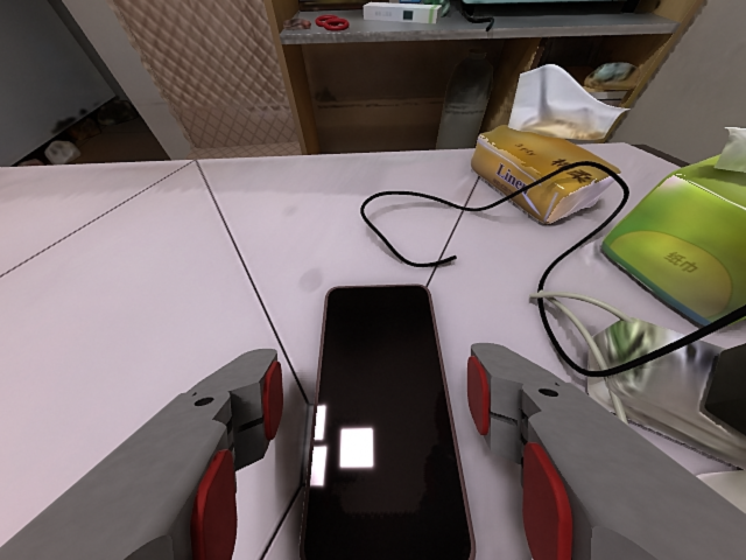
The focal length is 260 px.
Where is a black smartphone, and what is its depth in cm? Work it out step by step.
Pixel: (386, 457)
Edge pixels: (312, 421), (454, 421)
Size in the image = 454 - 312 = 142 px
True size ≈ 8.7 cm
Distance from the camera = focal length · true size / size in the image = 260 · 8.7 / 142 = 15.9 cm
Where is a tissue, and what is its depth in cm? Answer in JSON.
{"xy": [536, 97], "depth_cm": 28.1}
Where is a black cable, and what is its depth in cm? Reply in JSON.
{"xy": [619, 209], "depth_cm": 24.2}
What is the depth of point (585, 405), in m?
0.082
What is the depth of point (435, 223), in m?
0.277
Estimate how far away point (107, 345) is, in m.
0.203
